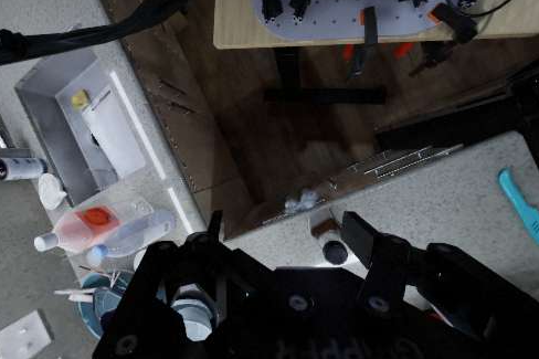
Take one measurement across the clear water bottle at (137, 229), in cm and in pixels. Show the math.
Physical span ≈ 7.7 cm
Opposite edges: (133, 220), (145, 246)
Apparent span = √((145 - 133)² + (246 - 220)²) = 29 px
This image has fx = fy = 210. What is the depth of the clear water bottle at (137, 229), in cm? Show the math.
Depth = focal length · physical span / apparent span = 210 · 7.7 / 29 = 55.8 cm
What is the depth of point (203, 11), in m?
1.446
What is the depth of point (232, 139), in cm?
150.7
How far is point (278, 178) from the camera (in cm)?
145.6
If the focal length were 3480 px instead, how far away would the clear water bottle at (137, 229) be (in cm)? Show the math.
Depth = focal length · physical span / apparent span = 3480 · 7.7 / 29 = 924.0 cm
